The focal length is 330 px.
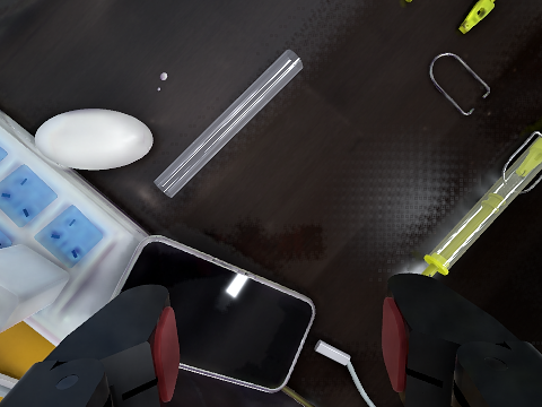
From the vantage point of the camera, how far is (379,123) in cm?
27.7

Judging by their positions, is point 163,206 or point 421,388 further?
point 163,206

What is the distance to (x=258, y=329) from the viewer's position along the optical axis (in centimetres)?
25.0

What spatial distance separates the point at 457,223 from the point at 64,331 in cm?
32.2

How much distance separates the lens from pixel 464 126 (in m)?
0.28

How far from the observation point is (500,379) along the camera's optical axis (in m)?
0.10

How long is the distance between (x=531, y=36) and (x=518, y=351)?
0.983 feet

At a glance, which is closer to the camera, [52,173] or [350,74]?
[52,173]

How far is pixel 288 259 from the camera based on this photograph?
27.6cm

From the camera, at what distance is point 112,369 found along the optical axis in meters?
0.12

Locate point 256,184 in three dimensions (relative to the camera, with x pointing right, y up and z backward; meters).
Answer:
(-0.012, 0.016, -0.272)

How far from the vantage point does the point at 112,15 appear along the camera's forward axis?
0.848ft

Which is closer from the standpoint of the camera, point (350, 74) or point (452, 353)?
point (452, 353)

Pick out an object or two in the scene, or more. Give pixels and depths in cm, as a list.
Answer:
- white rounded case (117, 133): 22.9 cm
- clear yellow tube (519, 170): 26.8 cm
- yellow plastic fitting (466, 25): 27.4 cm

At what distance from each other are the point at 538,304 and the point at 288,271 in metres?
0.23

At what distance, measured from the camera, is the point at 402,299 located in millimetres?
141

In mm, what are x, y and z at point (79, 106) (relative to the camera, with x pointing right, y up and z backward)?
(-152, 77, -260)

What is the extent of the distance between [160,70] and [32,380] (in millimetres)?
228
